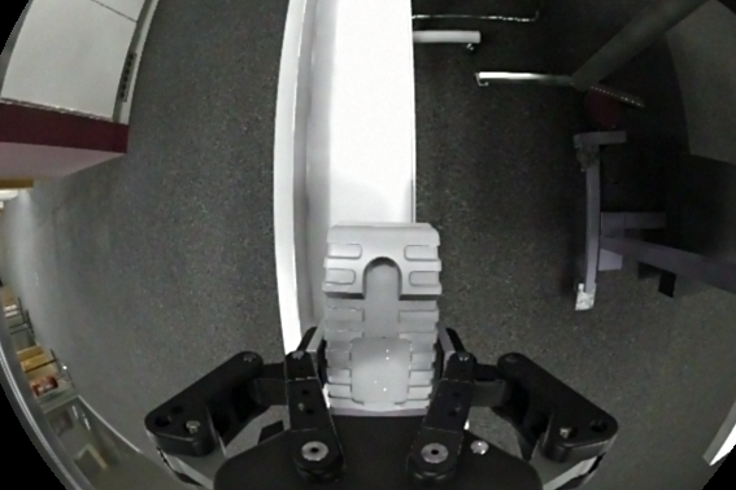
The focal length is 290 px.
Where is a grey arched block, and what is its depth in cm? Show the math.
Location: (391, 272)
Edges: (323, 315), (438, 318)
Apparent size = √((438 − 323)² + (318 − 315)²) = 115 px
Physical size ≈ 5.3 cm
Depth = focal length × physical size / apparent size = 290 × 5.3 / 115 = 13.4 cm
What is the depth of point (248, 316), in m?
1.019
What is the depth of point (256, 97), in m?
0.951
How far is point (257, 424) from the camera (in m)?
1.076
